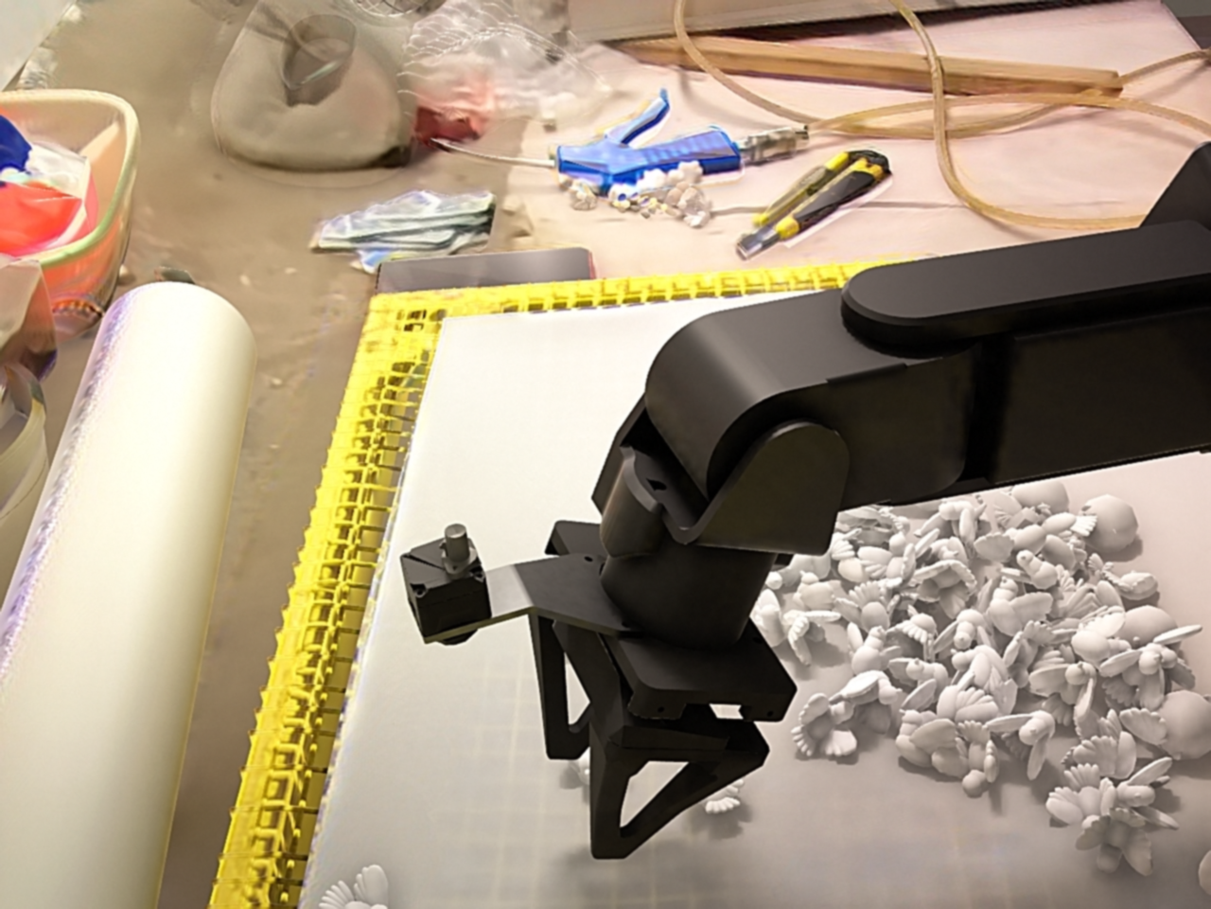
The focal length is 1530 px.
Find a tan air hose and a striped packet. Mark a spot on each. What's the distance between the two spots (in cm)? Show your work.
Tan air hose: pixel (1133, 104), depth ≈ 124.5 cm
Striped packet: pixel (404, 225), depth ≈ 119.1 cm
Difference across the image ≈ 59.6 cm
Depth difference = 124.5 - 119.1 = 5.4 cm
Straight-line distance = √(difference across the image² + depth difference²) = √(59.6² + 5.4²) = 59.8 cm
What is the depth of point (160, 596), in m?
0.73
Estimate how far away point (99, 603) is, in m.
0.70
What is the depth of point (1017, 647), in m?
0.69
